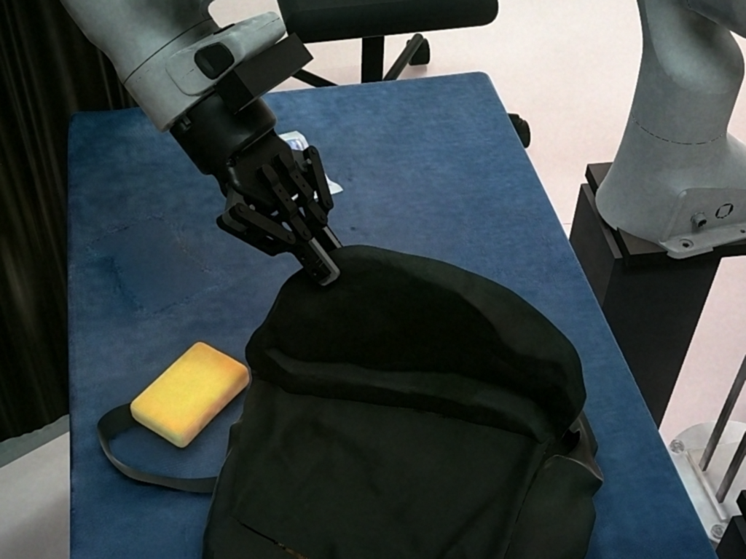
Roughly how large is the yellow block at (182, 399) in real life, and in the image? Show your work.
Physical size ≈ 11.0 cm
Edge pixels: (152, 430), (227, 355)
Size in the image = √((227 − 152)² + (430 − 355)²) = 106 px
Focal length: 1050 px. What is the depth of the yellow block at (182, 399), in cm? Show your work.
Distance from the camera = focal length × physical size ÷ size in the image = 1050 × 11.0 ÷ 106 = 109.0 cm
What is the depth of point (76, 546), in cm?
97.3
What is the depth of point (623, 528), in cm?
100.2
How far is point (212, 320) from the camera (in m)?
1.175
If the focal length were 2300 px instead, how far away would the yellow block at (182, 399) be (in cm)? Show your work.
Distance from the camera = focal length × physical size ÷ size in the image = 2300 × 11.0 ÷ 106 = 238.7 cm
